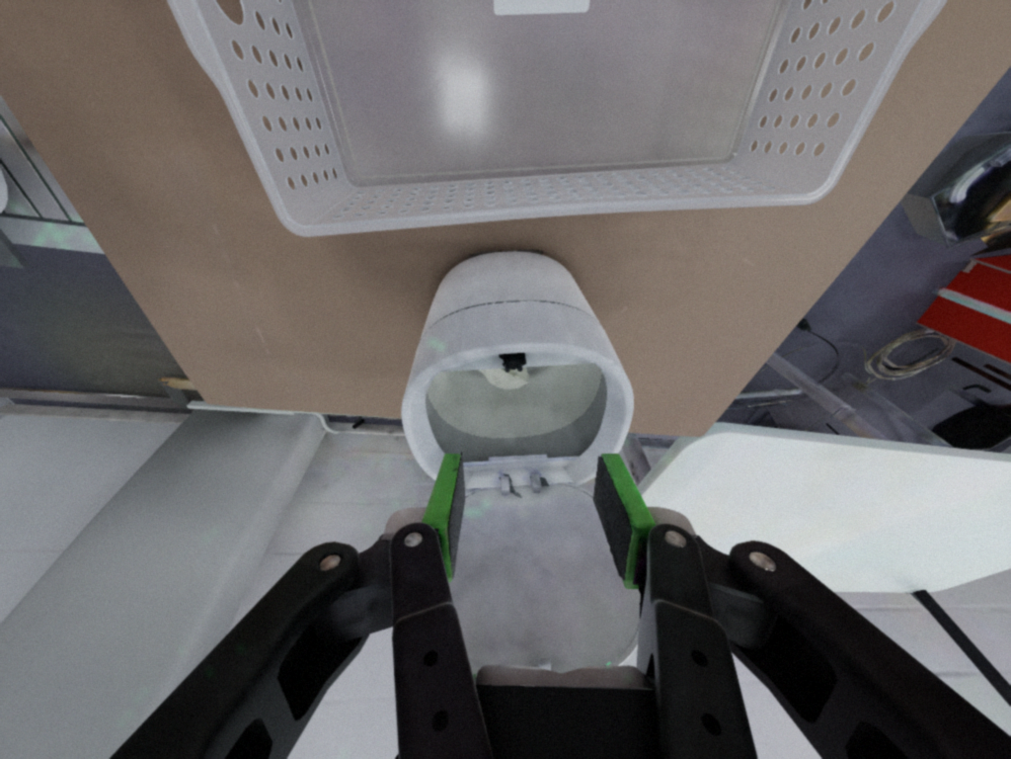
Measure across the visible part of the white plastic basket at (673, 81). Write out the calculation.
Real size: about 29.6 cm
Edge pixels: (232, 118), (871, 118)
Apparent size = 871 - 232 = 639 px
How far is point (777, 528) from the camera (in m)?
0.60
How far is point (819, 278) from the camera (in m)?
0.28
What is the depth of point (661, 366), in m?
0.34
